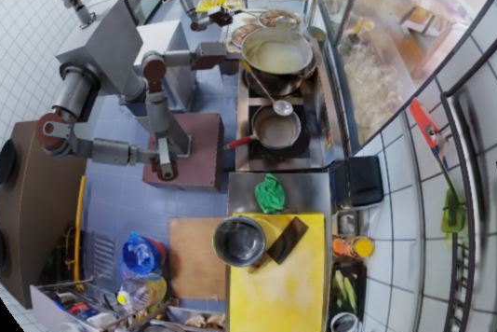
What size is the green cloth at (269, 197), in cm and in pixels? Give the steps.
Real size ≈ 15.5 cm
Edges: (265, 177), (273, 211)
Apparent size = √((273 − 265)² + (211 − 177)²) = 35 px
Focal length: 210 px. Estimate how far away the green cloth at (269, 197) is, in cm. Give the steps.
Depth = focal length × real size ÷ apparent size = 210 × 15.5 ÷ 35 = 93.0 cm
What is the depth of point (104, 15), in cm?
48.9
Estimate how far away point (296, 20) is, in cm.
152.2
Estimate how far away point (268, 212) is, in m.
0.877
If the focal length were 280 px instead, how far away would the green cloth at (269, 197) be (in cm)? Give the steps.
Depth = focal length × real size ÷ apparent size = 280 × 15.5 ÷ 35 = 124.0 cm
